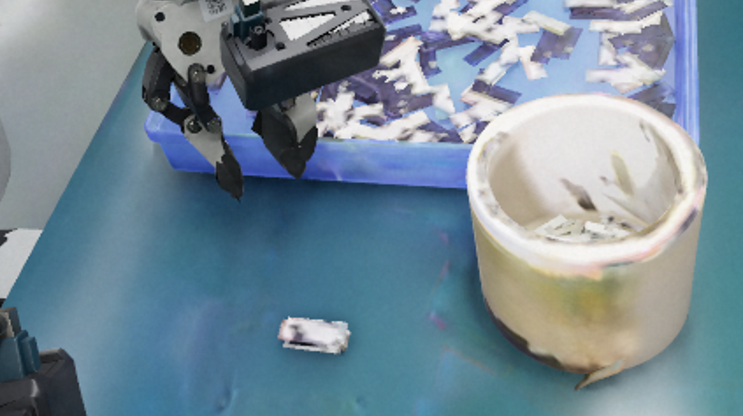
**For the beige pot, is its width over 0.17 m? Yes or no?**
No

**Which of the beige pot and the white flat rectangle at 378,132 is at the greater distance from the camera?**
white flat rectangle

